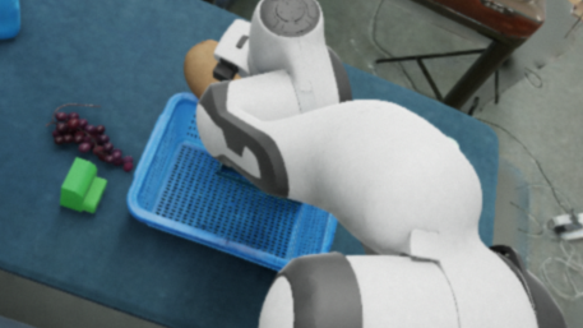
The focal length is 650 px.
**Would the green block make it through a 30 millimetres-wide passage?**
No

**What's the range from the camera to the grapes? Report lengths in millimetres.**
1166

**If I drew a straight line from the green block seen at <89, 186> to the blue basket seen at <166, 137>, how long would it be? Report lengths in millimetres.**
156

